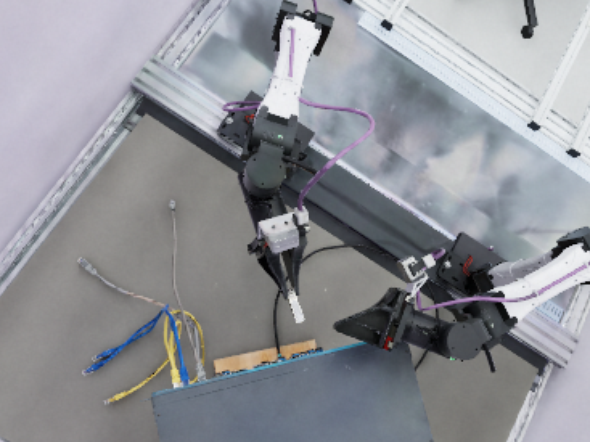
The surface at (381, 143) sits 1.51 m from the camera.
Between the surface at (198, 196) and the surface at (270, 21), the distance is 0.48 m.
Between the surface at (15, 40) and the surface at (270, 21), the one closer to the camera is the surface at (15, 40).
The range from the camera to the surface at (410, 208) is 1.48 m.
